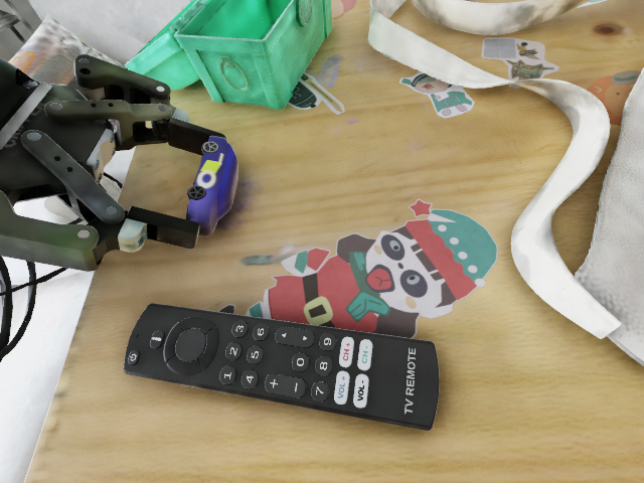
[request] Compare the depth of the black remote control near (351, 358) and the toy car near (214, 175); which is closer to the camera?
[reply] Pretty sure it's the black remote control.
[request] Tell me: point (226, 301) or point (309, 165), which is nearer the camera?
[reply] Point (226, 301) is in front.
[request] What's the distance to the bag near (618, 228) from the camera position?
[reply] About 18 cm from the camera.
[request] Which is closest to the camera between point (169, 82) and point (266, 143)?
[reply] Point (266, 143) is in front.
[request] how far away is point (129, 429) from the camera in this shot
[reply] I'd estimate 17 cm.
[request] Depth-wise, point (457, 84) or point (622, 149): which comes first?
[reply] Point (622, 149) is closest.
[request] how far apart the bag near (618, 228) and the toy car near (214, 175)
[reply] They're about 22 cm apart.
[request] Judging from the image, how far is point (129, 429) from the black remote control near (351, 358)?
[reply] I'd say 12 cm.
